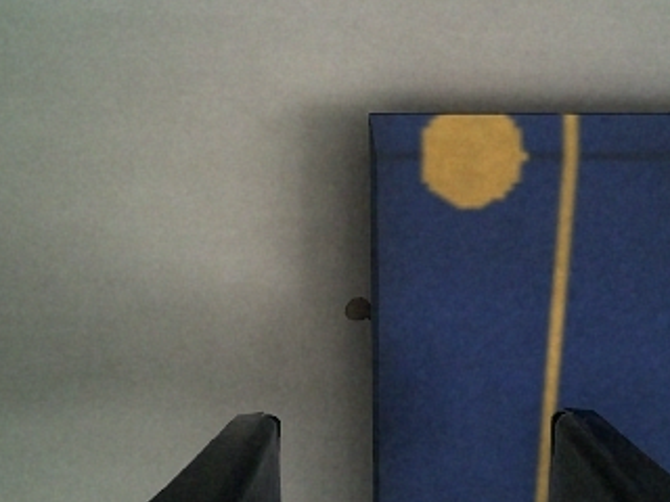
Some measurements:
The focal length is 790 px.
The surface at (470, 157) — depth? [m] 0.118
The surface at (463, 5) — depth? [m] 0.119
The surface at (229, 500) — depth? [m] 0.090
The surface at (363, 42) — depth? [m] 0.122
